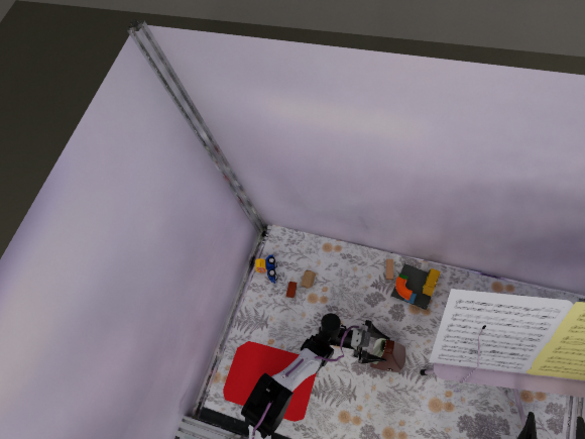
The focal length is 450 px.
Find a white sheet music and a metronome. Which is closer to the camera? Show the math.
White sheet music: at (516, 319), depth: about 83.6 cm
Metronome: at (390, 351), depth: about 131.6 cm
Comparison: 83.6 < 131.6
Answer: white sheet music
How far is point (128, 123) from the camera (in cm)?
96.3
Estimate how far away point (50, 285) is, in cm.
85.8
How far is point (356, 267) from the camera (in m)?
1.640
